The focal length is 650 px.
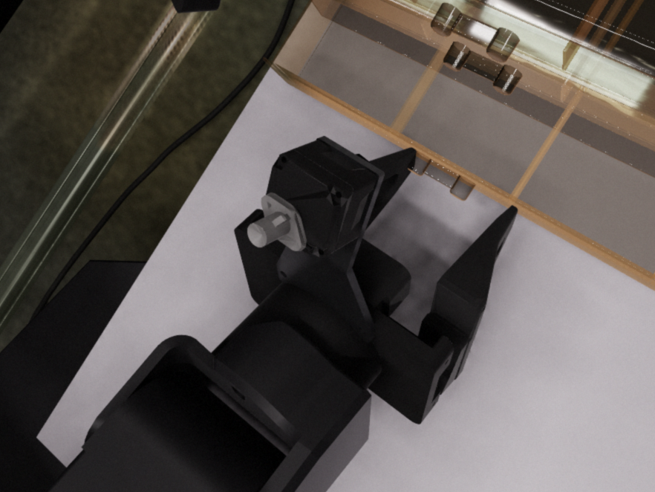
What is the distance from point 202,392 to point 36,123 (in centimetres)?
113.3

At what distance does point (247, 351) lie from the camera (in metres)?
0.233

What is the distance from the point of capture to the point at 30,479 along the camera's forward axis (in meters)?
0.817

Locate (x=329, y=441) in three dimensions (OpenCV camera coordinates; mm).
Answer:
(1, 68, 222)

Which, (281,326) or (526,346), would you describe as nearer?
(281,326)

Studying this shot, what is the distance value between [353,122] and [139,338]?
0.178 meters

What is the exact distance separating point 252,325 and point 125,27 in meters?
1.093

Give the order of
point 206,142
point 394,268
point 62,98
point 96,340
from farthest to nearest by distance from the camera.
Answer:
point 62,98, point 206,142, point 96,340, point 394,268

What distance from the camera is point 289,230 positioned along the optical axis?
0.636ft

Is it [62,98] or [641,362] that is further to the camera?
[62,98]

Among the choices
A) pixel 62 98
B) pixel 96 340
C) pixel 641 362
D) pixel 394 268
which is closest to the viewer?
pixel 394 268

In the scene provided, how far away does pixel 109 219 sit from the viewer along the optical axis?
113.6 centimetres

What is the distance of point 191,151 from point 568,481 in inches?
36.02

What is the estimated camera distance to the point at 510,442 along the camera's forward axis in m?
0.308

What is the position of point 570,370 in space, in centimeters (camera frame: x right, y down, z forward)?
(11.6, 5.9, 30.4)

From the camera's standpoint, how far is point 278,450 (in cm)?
23.8

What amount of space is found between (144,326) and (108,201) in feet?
2.674

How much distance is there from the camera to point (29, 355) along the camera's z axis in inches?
33.35

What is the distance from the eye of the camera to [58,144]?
3.936 feet

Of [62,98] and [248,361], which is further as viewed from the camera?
[62,98]

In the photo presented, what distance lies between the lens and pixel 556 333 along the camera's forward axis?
0.308m

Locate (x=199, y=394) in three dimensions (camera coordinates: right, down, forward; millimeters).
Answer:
(-48, 56, 243)

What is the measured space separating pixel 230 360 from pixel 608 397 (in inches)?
7.09
